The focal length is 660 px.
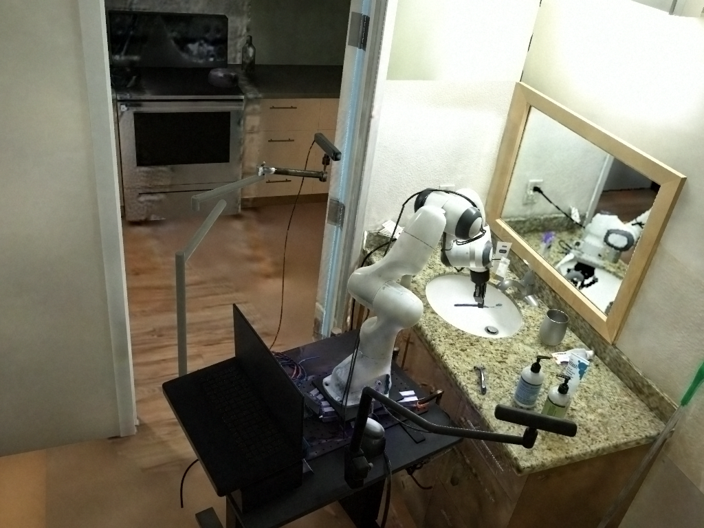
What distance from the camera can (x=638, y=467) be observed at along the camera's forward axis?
6.672 ft

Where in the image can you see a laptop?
(244, 442)

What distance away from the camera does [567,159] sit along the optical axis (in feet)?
7.710

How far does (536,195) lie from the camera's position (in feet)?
8.303

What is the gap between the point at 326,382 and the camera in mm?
2070

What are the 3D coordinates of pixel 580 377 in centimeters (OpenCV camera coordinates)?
(68.7, 34.0, 196.8)

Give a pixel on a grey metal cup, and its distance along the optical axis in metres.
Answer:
[555,328], 2.247 metres

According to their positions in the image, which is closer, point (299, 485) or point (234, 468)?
point (234, 468)

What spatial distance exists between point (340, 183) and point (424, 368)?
856 mm

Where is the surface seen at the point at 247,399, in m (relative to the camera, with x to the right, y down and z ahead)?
(-0.294, 0.381, 1.846)

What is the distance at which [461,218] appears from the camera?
1.924 meters

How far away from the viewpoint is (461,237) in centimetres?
195.2

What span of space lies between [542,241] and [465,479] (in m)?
0.946

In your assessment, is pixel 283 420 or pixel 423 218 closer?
pixel 283 420

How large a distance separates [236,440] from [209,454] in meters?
0.079

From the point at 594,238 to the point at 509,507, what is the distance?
0.947 meters

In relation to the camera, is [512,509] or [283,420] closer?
[283,420]

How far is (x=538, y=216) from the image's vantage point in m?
2.531

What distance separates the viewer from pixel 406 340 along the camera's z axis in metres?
2.495
